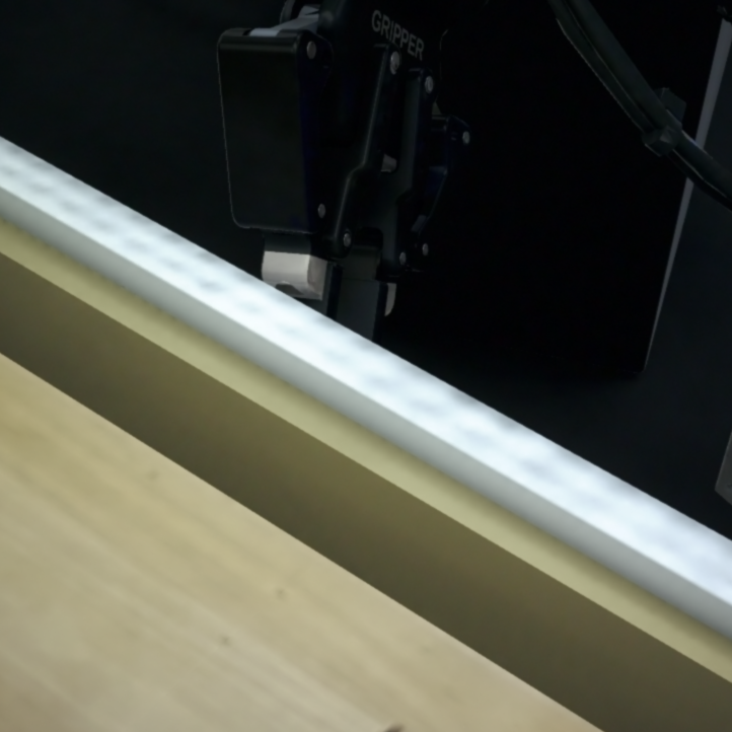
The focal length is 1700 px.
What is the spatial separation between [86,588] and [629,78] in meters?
0.193

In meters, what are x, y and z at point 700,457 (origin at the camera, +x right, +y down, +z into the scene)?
(0.324, 0.089, 1.645)

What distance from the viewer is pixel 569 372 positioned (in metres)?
1.730

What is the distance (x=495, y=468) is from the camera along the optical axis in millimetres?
424

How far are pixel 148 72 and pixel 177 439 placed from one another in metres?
1.694

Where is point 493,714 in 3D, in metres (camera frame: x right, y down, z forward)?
(0.023, 0.062, 0.304)

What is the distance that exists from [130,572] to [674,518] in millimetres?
150

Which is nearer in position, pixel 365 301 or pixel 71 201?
pixel 71 201

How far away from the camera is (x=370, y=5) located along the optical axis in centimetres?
52.0

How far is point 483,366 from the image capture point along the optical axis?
1729 mm

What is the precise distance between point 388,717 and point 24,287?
238 millimetres

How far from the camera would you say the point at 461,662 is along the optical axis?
313mm

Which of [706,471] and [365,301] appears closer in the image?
[365,301]

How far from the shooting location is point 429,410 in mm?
439

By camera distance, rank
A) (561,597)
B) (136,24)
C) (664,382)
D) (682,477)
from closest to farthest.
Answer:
(561,597), (682,477), (664,382), (136,24)

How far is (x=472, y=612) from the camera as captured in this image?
439 mm

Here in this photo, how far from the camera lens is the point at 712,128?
6.888 feet

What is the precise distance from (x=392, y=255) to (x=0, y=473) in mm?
230

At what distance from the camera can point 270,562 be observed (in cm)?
32.9

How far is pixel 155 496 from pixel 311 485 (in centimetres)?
11.9

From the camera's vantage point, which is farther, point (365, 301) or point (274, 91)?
point (365, 301)

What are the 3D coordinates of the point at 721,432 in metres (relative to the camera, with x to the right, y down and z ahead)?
(0.351, 0.066, 1.674)

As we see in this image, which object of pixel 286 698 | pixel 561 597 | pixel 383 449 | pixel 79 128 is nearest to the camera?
pixel 286 698
